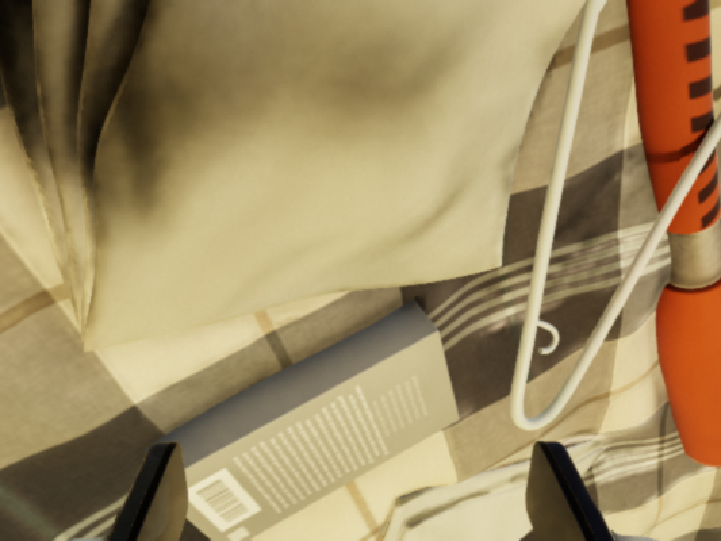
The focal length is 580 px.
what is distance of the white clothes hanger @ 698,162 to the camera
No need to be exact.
The white clothes hanger @ 698,162 lies at roughly 0.32 metres from the camera.
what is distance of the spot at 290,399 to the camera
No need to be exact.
The spot at 290,399 lies at roughly 0.32 metres from the camera.
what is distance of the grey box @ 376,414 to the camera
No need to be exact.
The grey box @ 376,414 lies at roughly 0.35 metres from the camera.
